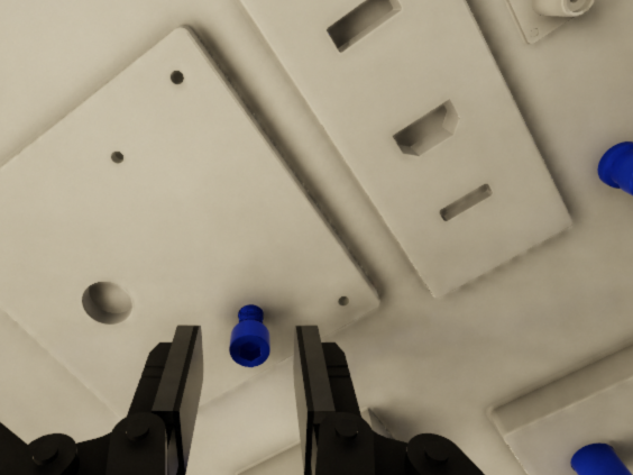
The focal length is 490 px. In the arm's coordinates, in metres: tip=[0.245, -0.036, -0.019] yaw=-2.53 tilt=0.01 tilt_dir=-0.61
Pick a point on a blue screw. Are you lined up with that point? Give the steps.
Blue screw: at (245, 341)
Spot straight below the gripper: (248, 342)
Error right in the picture ≈ -0.001 m
Error up in the picture ≈ 0.004 m
Picture right, in the arm's axes = (cos(yaw), sin(yaw)) = (cos(-2.53), sin(-2.53)) = (-0.819, -0.574)
Picture up, in the arm's axes = (-sin(yaw), cos(yaw)) = (0.574, -0.819)
Move = error right × picture right + error up × picture up = -0.001 × (-0.819, -0.574) + 0.004 × (0.574, -0.819) = (0.003, -0.003) m
Target = tip + move = (0.245, -0.036) + (0.003, -0.003) = (0.248, -0.039) m
Length of the move = √(0.003² + (-0.003)²) = 0.004 m
Lined up (within 0.02 m)? 0.004 < 0.02, so yes
